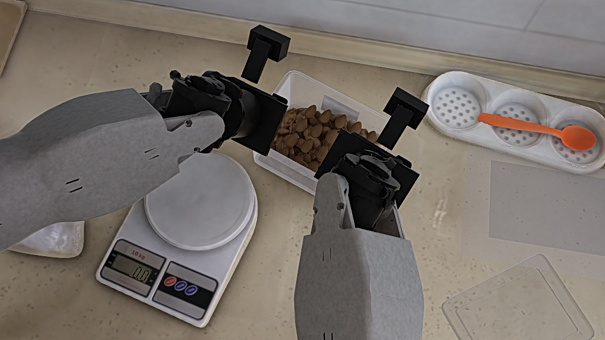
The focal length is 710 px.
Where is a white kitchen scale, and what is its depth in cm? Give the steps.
Pixel: (172, 265)
Edges: (148, 304), (224, 154)
Apparent size = sqrt((224 - 148)^2 + (304 - 154)^2) = 168 px
Actual size: about 21.8 cm
Distance from the camera = focal length * actual size / apparent size = 710 * 21.8 / 168 = 92.1 cm
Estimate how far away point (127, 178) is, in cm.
66.1
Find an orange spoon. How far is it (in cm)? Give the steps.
Pixel: (586, 139)
Edges: (478, 118), (596, 141)
Apparent size = sqrt((596 - 478)^2 + (141 - 118)^2) = 120 px
Actual size: about 17.5 cm
Distance from the camera = focal length * actual size / apparent size = 710 * 17.5 / 120 = 103.5 cm
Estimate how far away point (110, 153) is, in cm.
64.2
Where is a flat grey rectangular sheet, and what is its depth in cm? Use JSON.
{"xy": [543, 207], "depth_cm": 97.9}
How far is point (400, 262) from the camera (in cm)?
65.3
